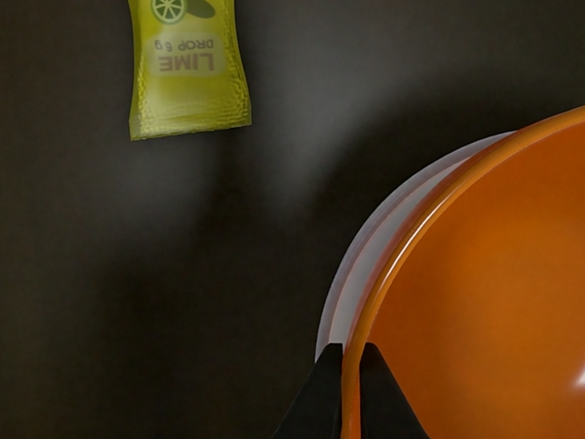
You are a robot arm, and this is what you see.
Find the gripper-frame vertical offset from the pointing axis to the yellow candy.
You need 5.6 cm up.
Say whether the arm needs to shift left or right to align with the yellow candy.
Looks like left.
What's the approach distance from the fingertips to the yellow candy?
It's 8.2 cm.
